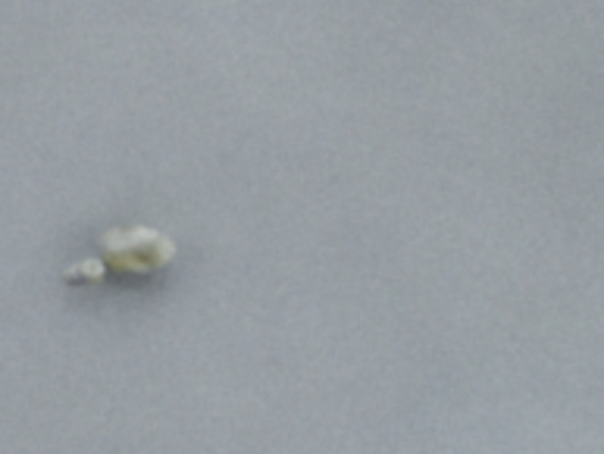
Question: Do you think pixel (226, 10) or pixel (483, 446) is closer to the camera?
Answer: pixel (226, 10)

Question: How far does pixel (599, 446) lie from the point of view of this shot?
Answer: about 26.1 centimetres

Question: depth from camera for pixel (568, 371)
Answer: about 25.4 centimetres

